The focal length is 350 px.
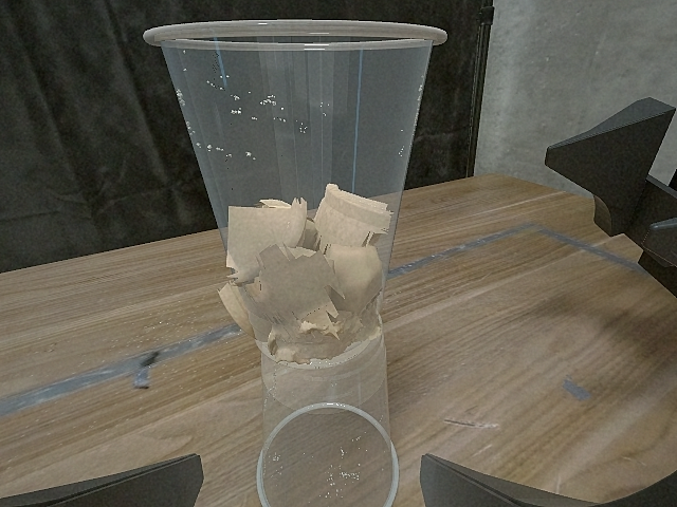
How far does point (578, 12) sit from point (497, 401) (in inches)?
29.62

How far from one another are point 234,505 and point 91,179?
44.8cm

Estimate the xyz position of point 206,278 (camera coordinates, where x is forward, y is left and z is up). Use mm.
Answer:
(446, 169, -32)

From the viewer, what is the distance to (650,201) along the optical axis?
0.242 m

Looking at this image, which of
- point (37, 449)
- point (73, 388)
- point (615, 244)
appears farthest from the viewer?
point (615, 244)

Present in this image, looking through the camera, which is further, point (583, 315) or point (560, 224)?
point (560, 224)

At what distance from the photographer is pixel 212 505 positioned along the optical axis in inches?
8.48

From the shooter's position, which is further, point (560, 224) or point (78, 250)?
point (560, 224)

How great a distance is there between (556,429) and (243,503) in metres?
0.227

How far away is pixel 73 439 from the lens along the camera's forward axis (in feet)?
0.832

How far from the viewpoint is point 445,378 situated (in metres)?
0.301

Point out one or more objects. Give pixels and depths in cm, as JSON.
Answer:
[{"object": "clear container", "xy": [288, 142], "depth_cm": 9.3}]

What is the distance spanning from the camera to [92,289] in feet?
1.392

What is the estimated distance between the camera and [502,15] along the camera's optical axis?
774 millimetres

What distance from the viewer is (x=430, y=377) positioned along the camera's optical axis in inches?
11.89

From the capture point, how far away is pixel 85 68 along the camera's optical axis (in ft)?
1.380

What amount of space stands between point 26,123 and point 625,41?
90.9cm

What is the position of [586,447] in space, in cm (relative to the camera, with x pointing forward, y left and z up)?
(24.6, -17.6, -13.7)
